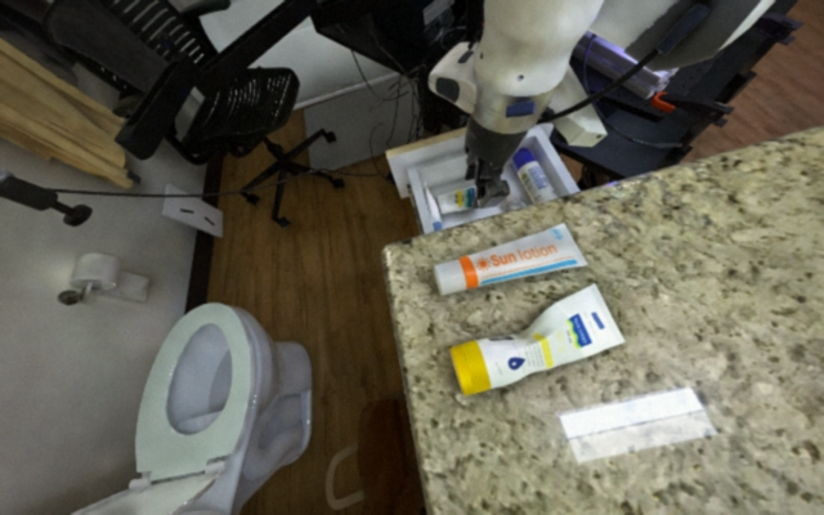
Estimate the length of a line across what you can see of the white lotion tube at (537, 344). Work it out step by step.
Real size ≈ 16.2 cm
Endpoints: (458, 380), (610, 312)
Size in pixels = sqrt((610 - 458)^2 + (380 - 312)^2) = 167 px
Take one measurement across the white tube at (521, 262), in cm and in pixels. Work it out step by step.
Real size ≈ 4.2 cm
Endpoints: (515, 239), (526, 276)
Size in pixels = sqrt((526 - 515)^2 + (276 - 239)^2) = 39 px
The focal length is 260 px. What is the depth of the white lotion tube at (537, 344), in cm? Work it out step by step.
Distance from the camera = focal length * real size / size in pixels = 260 * 16.2 / 167 = 25.2 cm
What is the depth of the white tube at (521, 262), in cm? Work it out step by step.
Distance from the camera = focal length * real size / size in pixels = 260 * 4.2 / 39 = 28.0 cm
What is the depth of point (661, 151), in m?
0.446
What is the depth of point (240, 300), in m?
1.301
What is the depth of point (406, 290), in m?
0.306
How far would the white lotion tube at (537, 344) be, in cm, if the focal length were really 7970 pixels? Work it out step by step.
Distance from the camera = focal length * real size / size in pixels = 7970 * 16.2 / 167 = 773.1 cm
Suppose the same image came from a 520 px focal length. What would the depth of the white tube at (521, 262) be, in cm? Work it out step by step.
Distance from the camera = focal length * real size / size in pixels = 520 * 4.2 / 39 = 56.0 cm
